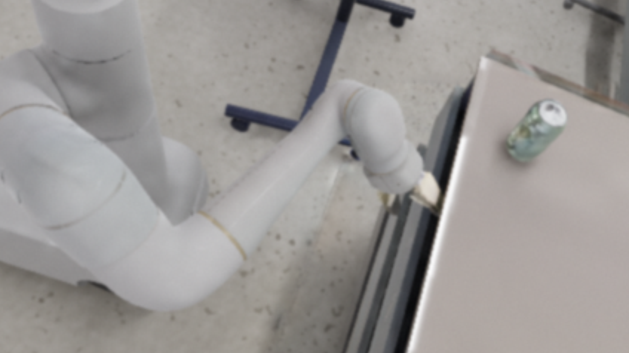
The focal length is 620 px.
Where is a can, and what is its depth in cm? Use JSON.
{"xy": [534, 140], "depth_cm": 104.3}
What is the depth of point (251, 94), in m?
2.007
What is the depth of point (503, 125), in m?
1.141
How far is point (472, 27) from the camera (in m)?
2.430
